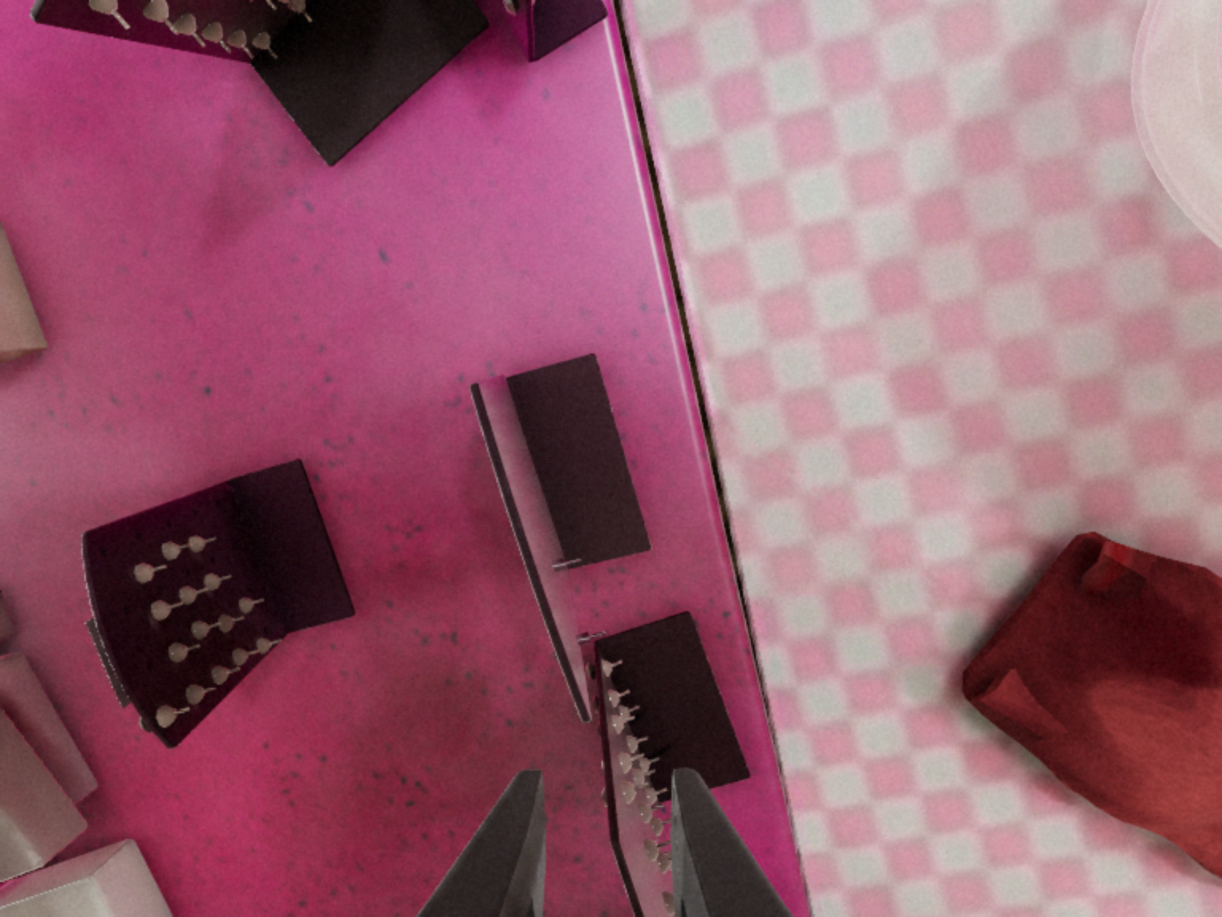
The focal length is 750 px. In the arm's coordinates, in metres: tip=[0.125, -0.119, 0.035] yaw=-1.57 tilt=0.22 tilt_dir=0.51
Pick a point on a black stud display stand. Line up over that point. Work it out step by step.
Black stud display stand: pixel (651, 688)
Where the gripper would land: (655, 536)
Offset right in the image ≈ -0.001 m
Offset up in the image ≈ -0.048 m
Image right, in the arm's axes = (cos(yaw), sin(yaw)) = (cos(-1.57), sin(-1.57)) = (0.001, -1.000)
Image up, in the arm's axes = (-sin(yaw), cos(yaw)) = (1.000, 0.001)
Move = offset right · image right + offset up · image up = -0.001 · (0.001, -1.000) + (-0.048) · (1.000, 0.001) = (-0.048, 0.001) m
Target = tip + move = (0.125, -0.119) + (-0.048, 0.001) = (0.077, -0.118) m
Distance to move = √((-0.048)² + 0.001²) = 0.048 m
Lined up before moving (within 0.02 m)? 0.048 ≥ 0.02, so no
